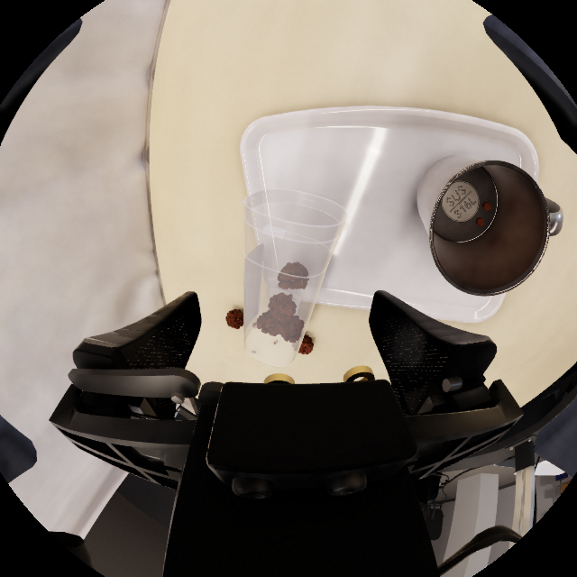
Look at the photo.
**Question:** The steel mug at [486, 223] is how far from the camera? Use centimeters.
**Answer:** 14.7 cm

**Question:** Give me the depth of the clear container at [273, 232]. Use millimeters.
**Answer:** 142 mm

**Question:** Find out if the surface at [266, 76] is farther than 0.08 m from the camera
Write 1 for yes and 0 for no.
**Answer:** 1

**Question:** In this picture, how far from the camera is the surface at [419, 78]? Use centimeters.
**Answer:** 11.0 cm

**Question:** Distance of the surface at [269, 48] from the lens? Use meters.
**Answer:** 0.130 m

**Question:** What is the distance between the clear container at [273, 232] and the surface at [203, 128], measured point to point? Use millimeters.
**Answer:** 167 mm

